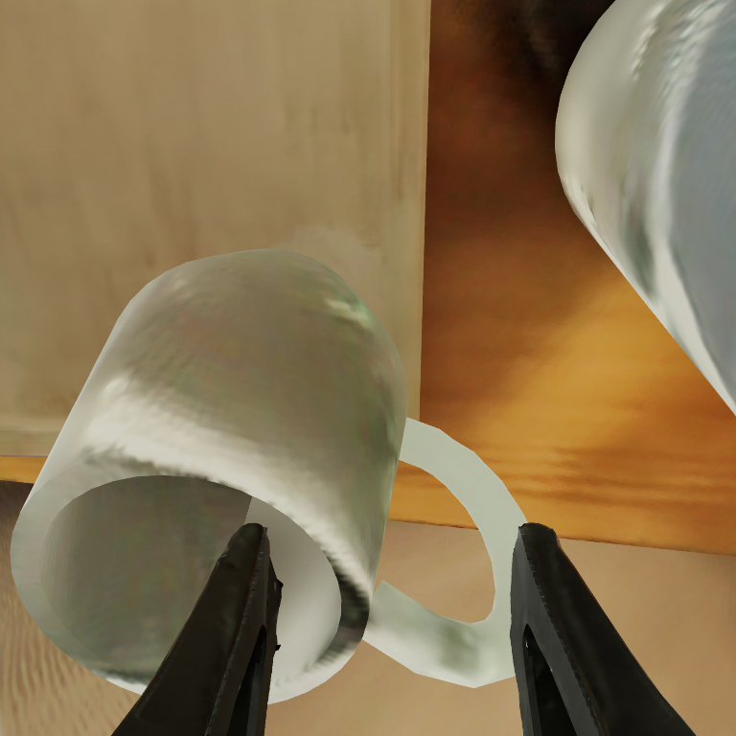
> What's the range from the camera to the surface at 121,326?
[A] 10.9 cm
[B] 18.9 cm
B
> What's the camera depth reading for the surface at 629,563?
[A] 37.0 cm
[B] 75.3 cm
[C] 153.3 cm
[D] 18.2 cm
A
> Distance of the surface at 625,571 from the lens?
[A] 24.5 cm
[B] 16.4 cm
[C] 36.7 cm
C
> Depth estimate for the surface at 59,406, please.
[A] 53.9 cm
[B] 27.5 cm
B
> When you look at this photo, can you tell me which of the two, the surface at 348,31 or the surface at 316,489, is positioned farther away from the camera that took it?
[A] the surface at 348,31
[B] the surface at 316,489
A
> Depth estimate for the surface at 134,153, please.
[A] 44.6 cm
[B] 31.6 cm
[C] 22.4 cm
C
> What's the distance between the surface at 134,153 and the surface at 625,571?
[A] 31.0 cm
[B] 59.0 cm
A
